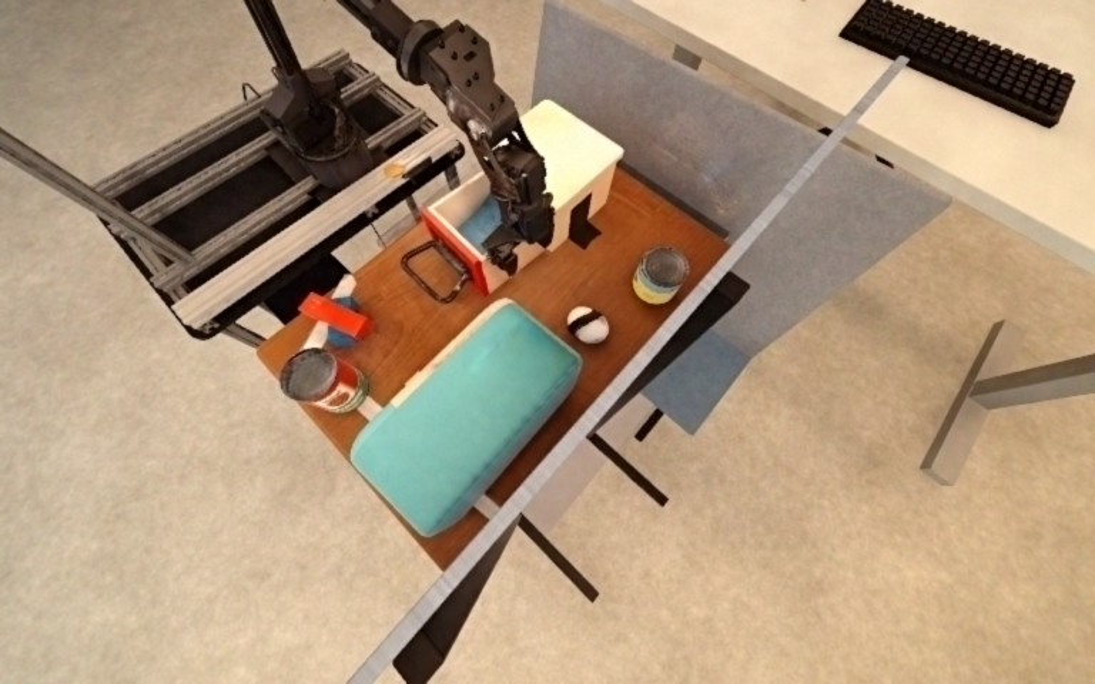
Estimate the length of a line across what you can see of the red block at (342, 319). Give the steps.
Actual size ≈ 9.2 cm
Edge pixels: (303, 301), (366, 330)
Apparent size = √((366 − 303)² + (330 − 301)²) = 69 px
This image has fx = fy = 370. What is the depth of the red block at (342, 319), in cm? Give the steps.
Distance = focal length × actual size ÷ apparent size = 370 × 9.2 ÷ 69 = 49.3 cm
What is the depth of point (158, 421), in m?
1.103
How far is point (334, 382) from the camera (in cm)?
40.5
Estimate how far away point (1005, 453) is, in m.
1.115
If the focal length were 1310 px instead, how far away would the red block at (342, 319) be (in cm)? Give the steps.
Distance = focal length × actual size ÷ apparent size = 1310 × 9.2 ÷ 69 = 174.7 cm
